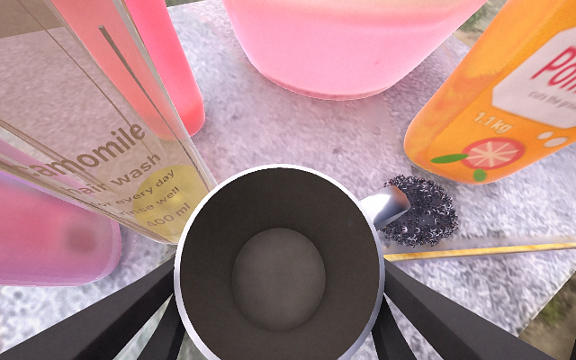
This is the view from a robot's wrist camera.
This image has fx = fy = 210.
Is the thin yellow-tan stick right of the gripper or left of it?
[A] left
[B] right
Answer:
B
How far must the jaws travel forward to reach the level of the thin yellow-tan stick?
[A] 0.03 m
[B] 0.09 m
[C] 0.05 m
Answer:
C
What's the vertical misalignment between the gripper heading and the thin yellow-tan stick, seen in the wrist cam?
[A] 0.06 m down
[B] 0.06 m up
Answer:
A
